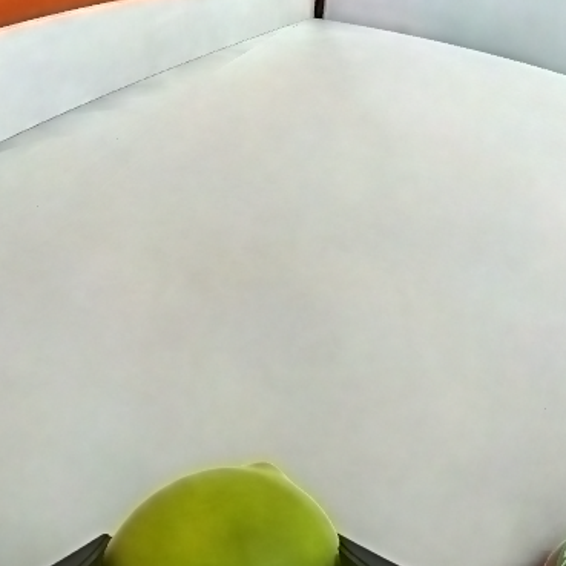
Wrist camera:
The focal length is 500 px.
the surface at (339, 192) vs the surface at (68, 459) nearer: the surface at (68, 459)
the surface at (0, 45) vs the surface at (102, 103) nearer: the surface at (0, 45)
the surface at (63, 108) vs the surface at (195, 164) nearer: the surface at (195, 164)
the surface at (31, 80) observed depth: 394 millimeters
